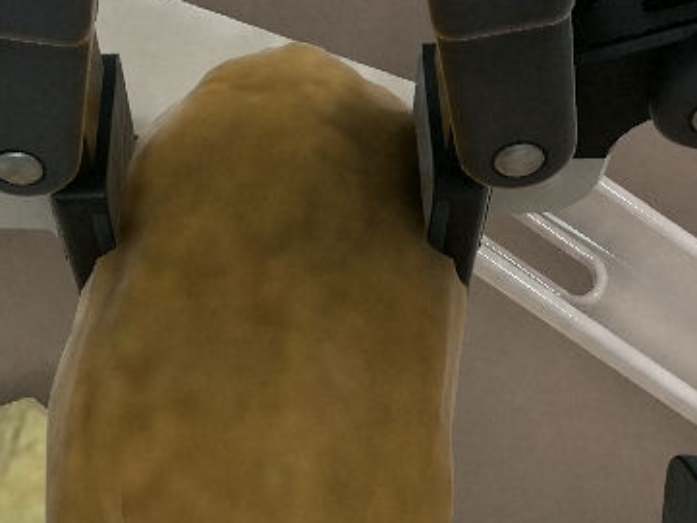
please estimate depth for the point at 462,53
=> 10.4 centimetres
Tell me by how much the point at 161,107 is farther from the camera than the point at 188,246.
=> 16.0 centimetres
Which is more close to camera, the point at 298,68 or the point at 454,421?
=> the point at 298,68
